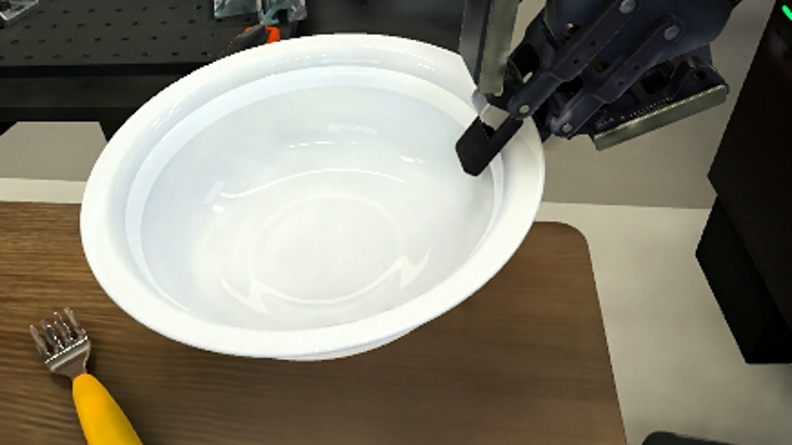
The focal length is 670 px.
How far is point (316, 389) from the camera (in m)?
0.35
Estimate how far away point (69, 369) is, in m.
0.37
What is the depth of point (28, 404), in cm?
36.3
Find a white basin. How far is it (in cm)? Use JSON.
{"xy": [275, 253], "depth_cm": 35.8}
